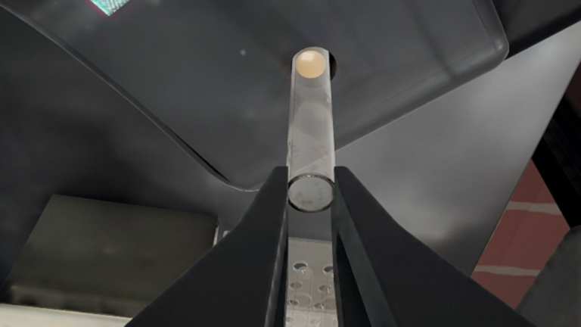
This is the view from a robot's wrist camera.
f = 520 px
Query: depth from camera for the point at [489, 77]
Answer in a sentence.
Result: It's 249 mm away.
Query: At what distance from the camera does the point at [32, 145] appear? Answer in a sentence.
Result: I'd estimate 278 mm.
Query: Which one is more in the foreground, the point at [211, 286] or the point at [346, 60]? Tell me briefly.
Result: Looks like the point at [211, 286].
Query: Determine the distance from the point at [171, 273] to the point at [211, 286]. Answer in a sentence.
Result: They're about 216 mm apart.
